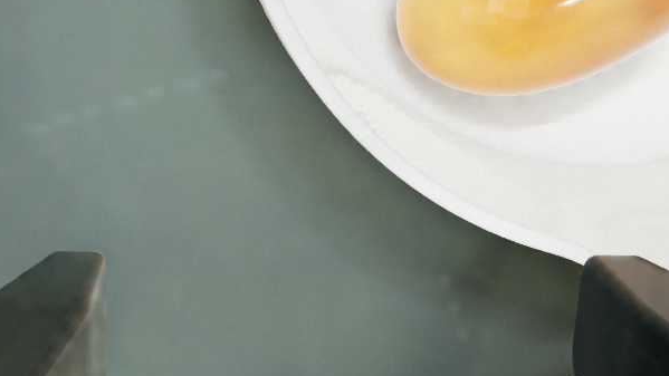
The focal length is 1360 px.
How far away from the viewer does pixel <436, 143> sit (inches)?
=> Pixel <436, 143> sits about 7.1 inches away.
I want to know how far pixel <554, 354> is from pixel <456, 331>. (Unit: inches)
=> They're about 0.6 inches apart.
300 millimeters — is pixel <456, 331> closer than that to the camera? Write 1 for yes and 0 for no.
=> 1
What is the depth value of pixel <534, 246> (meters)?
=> Depth: 0.172 meters.
